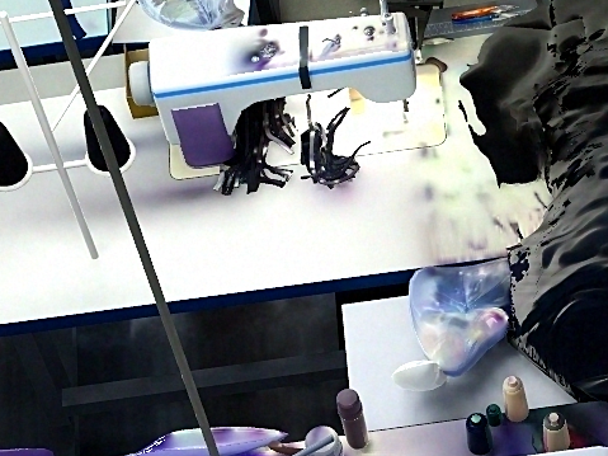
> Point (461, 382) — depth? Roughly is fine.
4.2 m
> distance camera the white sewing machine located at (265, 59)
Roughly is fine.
4.3 m
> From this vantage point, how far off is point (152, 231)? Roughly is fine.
4.4 m
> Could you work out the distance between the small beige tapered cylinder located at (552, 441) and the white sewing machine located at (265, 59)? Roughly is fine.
0.8 m
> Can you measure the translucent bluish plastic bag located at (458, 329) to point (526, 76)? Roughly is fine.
0.5 m
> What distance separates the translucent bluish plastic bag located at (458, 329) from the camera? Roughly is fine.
4.2 m
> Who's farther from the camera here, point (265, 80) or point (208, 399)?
point (208, 399)
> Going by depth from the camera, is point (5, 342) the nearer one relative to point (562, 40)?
no
